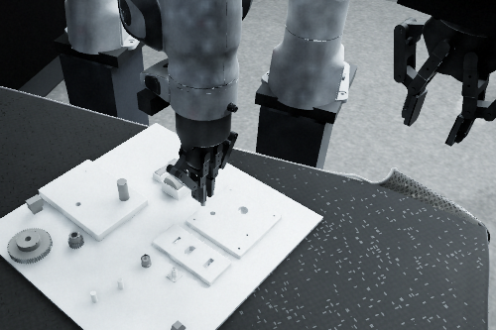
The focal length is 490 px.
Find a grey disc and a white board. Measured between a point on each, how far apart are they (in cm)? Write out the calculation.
Grey disc: pixel (23, 243), depth ≈ 71.8 cm
White board: pixel (217, 251), depth ≈ 74.6 cm
Offset in the image plane ≈ 28.3 cm
Depth offset = 74.6 - 71.8 = 2.8 cm
Straight-line distance = √(offset in the image plane² + depth offset²) = √(28.3² + 2.8²) = 28.4 cm
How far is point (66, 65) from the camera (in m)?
1.17
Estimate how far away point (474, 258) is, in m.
0.76
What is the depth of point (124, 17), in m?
0.61
